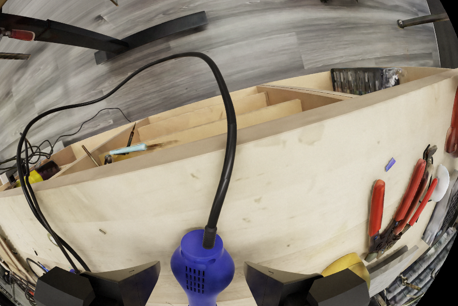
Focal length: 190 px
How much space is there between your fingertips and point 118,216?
3.5 in.
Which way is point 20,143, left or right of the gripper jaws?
It's left for point 20,143.
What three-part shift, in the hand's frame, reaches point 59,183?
6.2 in to the left, 2.6 in up and 0.5 in forward to reach point 59,183.
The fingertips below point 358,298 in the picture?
No.
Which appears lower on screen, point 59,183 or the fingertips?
The fingertips are lower in the picture.
